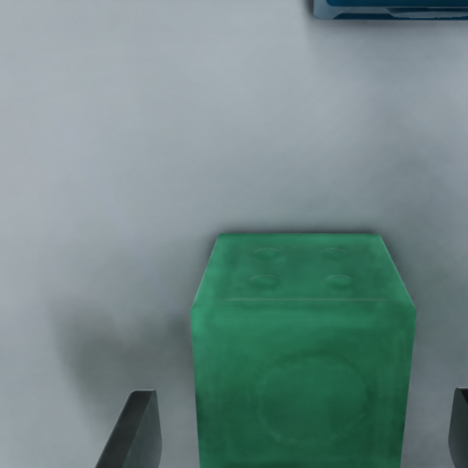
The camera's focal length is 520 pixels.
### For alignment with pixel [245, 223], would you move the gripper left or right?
left

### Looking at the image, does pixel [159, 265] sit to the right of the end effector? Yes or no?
No

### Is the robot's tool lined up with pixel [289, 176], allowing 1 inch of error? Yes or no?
No

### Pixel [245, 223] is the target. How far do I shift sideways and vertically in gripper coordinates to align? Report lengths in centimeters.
left: 1.9 / up: 3.6

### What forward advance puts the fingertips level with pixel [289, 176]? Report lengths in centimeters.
4.3

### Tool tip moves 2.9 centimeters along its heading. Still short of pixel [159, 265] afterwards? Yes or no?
Yes

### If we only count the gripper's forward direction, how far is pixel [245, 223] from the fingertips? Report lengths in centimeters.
4.3

